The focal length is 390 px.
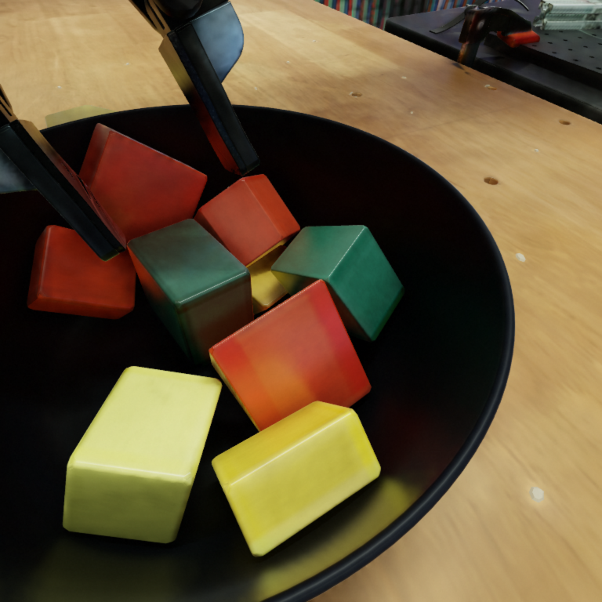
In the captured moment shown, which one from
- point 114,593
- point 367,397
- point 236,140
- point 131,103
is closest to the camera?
point 114,593

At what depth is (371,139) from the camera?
5.72 inches

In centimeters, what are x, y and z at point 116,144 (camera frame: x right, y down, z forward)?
(-6.2, -5.3, 13.0)

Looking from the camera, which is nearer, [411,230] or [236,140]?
[236,140]

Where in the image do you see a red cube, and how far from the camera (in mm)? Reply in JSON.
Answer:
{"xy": [267, 364], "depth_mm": 114}

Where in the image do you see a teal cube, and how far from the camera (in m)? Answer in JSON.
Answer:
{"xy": [191, 281], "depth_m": 0.126}

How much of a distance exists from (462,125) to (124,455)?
33.0cm

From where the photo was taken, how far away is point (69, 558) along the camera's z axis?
9.0cm

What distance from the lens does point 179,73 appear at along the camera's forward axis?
10.5 cm

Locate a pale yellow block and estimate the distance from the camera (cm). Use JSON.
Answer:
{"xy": [151, 456], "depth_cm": 8.9}

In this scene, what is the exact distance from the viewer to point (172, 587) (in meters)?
0.082

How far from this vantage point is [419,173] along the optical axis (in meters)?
0.133

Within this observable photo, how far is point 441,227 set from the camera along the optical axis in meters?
0.127

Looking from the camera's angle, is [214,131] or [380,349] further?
[380,349]

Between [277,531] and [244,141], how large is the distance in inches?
3.93

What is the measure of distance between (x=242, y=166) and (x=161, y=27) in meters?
0.040

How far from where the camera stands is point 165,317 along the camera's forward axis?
0.146 m

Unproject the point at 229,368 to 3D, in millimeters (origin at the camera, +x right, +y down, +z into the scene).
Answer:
(-20, 19, 109)

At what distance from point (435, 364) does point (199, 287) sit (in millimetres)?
77

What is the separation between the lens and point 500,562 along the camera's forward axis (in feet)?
0.369
